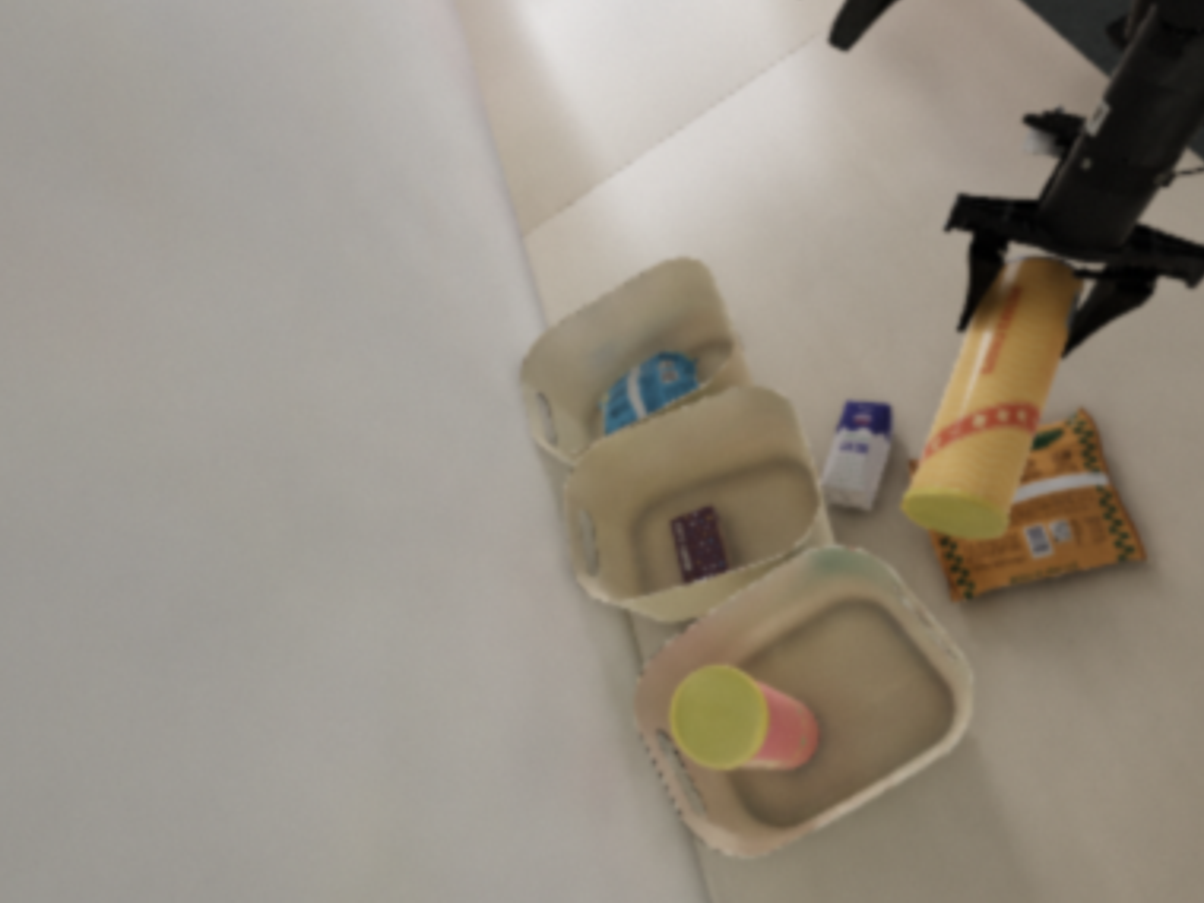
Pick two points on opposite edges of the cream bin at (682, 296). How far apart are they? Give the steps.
Real size ≈ 25.4 cm
Edges: (526, 402), (729, 313)
Size in the image = √((729 − 526)² + (402 − 313)²) = 222 px
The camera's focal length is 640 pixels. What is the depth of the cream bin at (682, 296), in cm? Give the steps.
Depth = focal length × real size ÷ size in the image = 640 × 25.4 ÷ 222 = 73.2 cm
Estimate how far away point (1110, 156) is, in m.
0.377
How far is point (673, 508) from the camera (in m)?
0.750
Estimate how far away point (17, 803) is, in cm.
19.4
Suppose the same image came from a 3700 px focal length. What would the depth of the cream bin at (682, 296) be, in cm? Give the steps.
Depth = focal length × real size ÷ size in the image = 3700 × 25.4 ÷ 222 = 423.3 cm
